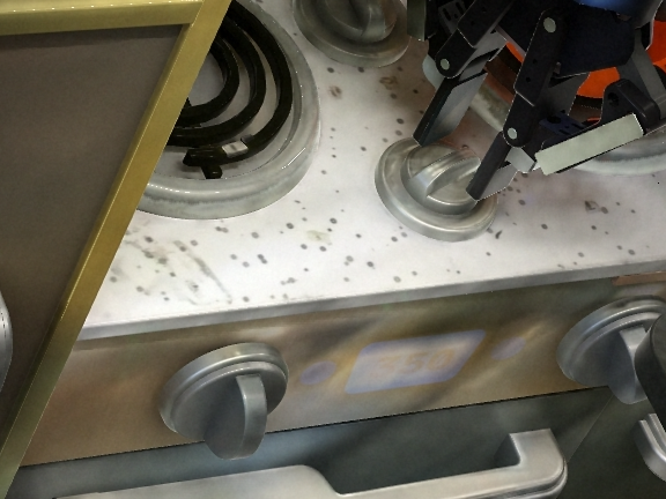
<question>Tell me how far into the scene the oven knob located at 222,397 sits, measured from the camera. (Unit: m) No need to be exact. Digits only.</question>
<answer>1.2</answer>
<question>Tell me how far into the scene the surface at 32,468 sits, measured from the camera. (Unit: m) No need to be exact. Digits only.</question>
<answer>1.3</answer>
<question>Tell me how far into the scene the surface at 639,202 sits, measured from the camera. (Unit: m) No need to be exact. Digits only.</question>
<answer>1.3</answer>
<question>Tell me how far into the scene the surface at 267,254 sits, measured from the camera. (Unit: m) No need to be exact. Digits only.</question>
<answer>1.2</answer>
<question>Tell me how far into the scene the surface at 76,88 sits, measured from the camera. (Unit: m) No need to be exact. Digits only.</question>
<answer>1.1</answer>
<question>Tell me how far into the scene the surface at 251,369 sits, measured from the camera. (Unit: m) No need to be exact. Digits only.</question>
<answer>1.2</answer>
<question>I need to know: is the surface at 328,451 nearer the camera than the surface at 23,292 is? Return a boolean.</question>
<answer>False</answer>
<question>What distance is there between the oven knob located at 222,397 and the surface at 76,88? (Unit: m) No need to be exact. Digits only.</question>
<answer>0.2</answer>
